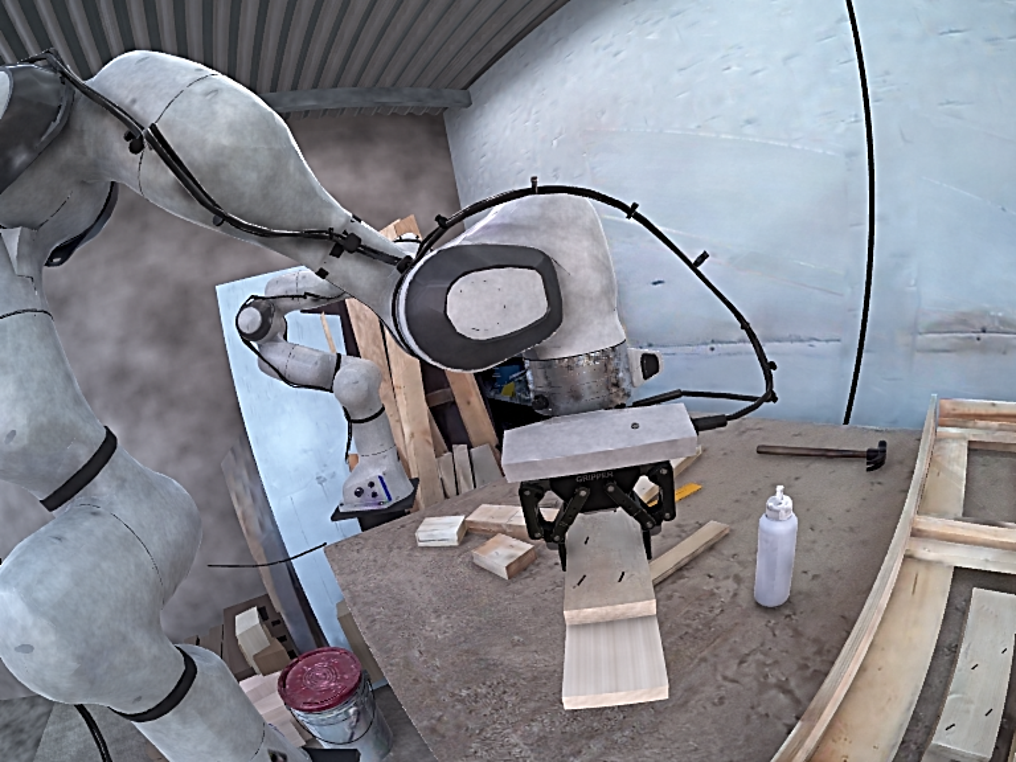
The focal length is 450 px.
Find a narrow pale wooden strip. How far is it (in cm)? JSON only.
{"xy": [662, 562], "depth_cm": 67.2}
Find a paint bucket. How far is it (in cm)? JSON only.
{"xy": [345, 732], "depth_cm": 107.8}
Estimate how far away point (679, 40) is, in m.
1.075
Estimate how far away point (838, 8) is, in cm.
64.1
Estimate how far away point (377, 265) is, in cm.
37.6
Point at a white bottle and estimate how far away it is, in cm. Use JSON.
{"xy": [766, 592], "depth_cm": 49.9}
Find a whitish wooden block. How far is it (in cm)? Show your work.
Location: (430, 529)
Edge pixels: (415, 533), (466, 529)
Span in pixels = √((466 - 415)² + (533 - 529)²) = 51 px
Actual span ≈ 11.3 cm
Depth = focal length × actual span / span in pixels = 450 × 11.3 / 51 = 99.7 cm
